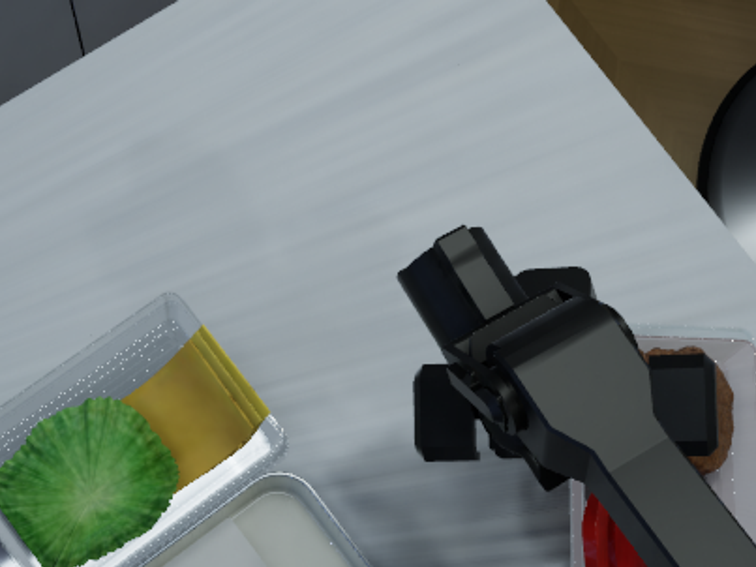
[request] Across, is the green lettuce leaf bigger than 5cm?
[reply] Yes
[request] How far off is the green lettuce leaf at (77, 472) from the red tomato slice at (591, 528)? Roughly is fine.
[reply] ~35cm
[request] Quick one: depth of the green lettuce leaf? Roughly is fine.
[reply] I'd say 94cm.
